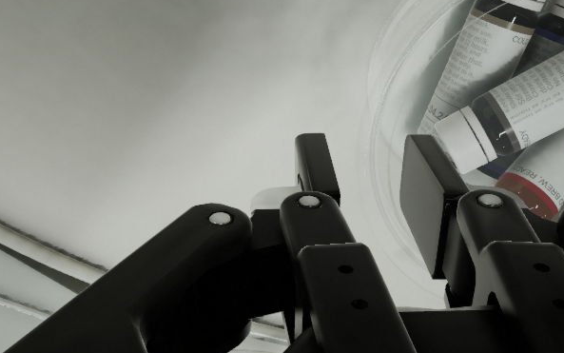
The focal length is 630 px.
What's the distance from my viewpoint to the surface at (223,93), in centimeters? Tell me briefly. Its depth is about 26.7 cm.
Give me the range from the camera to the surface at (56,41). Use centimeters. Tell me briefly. Depth: 25.7 cm.
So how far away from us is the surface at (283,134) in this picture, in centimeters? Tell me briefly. Roughly 27.4 cm.
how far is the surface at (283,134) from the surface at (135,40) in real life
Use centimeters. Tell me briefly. Somewhere around 7.3 cm.
